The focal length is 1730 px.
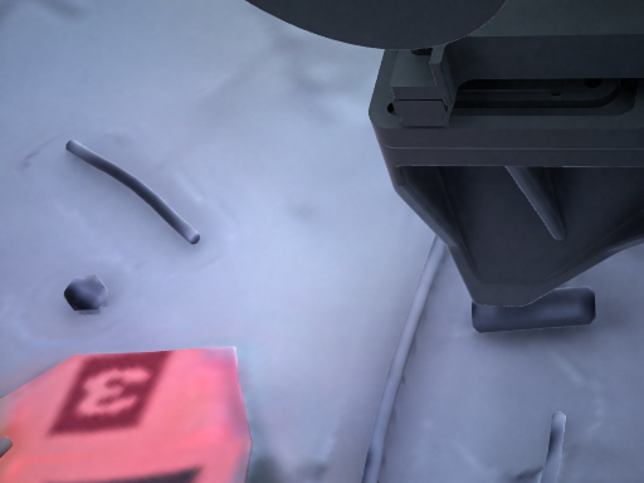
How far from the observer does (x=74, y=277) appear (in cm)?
42.2

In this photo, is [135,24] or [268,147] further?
[135,24]

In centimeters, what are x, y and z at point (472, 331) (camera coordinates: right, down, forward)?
(3.5, 2.1, 39.9)

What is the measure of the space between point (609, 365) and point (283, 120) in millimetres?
115

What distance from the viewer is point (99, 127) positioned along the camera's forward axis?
45.9 centimetres

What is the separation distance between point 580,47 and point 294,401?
139mm

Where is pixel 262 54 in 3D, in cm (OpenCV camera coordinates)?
(-1.6, -5.1, 46.8)

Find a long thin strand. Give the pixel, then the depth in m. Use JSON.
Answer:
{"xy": [393, 376], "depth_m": 0.389}

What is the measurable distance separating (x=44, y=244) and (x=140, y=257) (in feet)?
0.086

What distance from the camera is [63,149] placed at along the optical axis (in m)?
0.456

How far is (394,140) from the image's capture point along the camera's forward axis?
30.3 centimetres

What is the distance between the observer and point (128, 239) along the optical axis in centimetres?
43.2

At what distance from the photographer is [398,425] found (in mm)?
385

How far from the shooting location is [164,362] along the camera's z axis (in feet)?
1.324

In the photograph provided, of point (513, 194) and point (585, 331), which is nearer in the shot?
point (513, 194)

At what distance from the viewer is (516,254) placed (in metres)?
0.356

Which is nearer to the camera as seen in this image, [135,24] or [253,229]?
[253,229]

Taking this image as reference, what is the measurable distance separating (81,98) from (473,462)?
15.9 cm

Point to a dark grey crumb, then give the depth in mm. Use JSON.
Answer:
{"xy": [82, 299], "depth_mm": 417}
